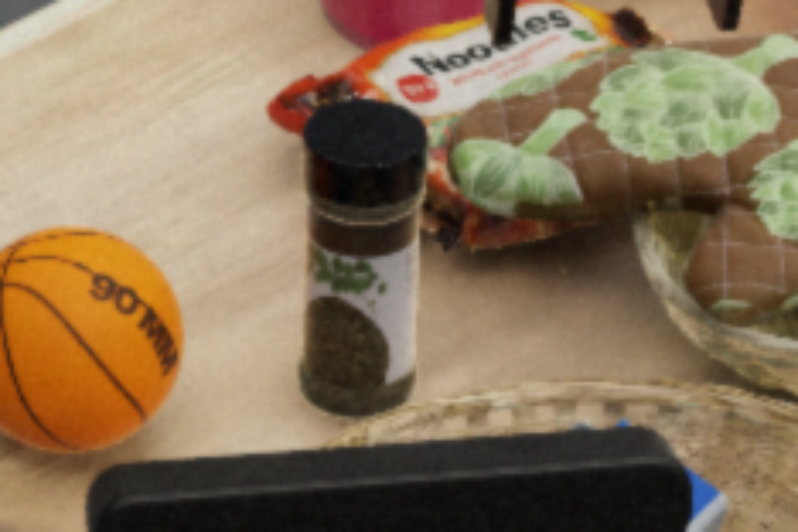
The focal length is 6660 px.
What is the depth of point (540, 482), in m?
1.938
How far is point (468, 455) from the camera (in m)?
1.946
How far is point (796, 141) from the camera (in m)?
2.714
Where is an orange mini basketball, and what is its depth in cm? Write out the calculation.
Position in the image: (83, 352)
Endpoints: (19, 238), (120, 439)
Apparent size = sqrt((120 - 19)^2 + (439 - 238)^2) = 225 px
True size: about 8.8 cm
Depth = focal length * true size / apparent size = 6660 * 8.8 / 225 = 260.5 cm
